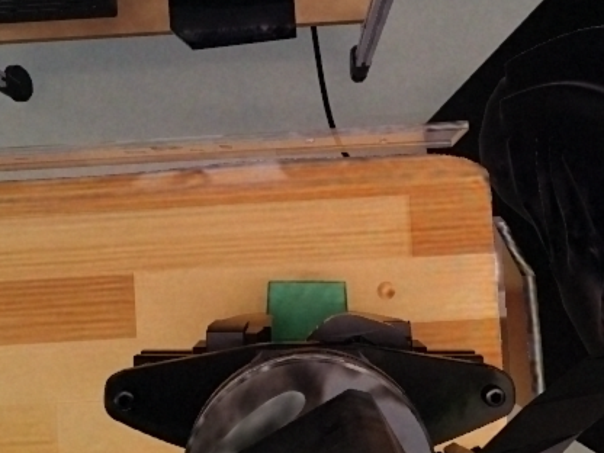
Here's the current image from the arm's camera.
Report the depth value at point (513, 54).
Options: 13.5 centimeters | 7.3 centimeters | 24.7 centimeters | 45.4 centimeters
45.4 centimeters
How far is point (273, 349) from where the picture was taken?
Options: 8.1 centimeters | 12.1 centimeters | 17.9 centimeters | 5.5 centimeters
12.1 centimeters
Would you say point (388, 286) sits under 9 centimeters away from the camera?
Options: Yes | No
No
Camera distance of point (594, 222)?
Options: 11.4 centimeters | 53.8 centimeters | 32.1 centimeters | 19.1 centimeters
32.1 centimeters
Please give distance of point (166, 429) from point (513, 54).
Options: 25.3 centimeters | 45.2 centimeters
45.2 centimeters
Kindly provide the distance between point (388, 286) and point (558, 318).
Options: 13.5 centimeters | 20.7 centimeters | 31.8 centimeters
31.8 centimeters
